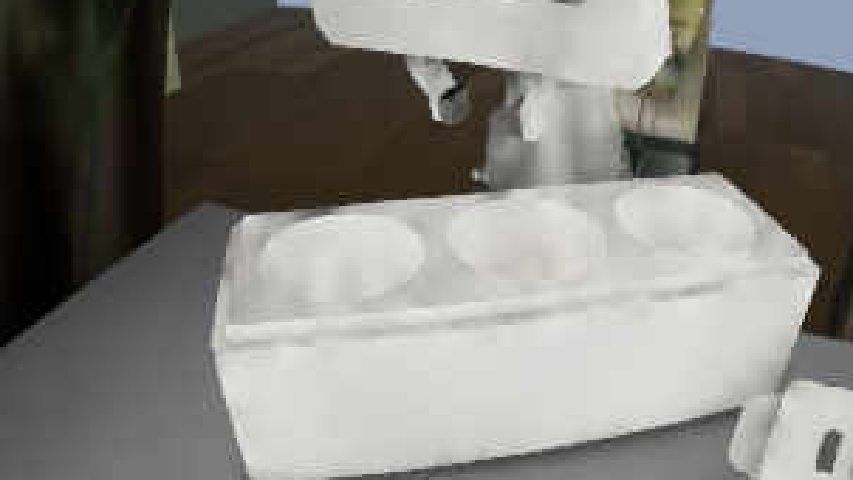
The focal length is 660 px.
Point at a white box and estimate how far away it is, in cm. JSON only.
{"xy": [394, 391], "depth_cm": 37.0}
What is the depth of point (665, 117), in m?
0.932
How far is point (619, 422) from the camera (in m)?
0.415
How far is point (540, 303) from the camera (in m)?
0.366
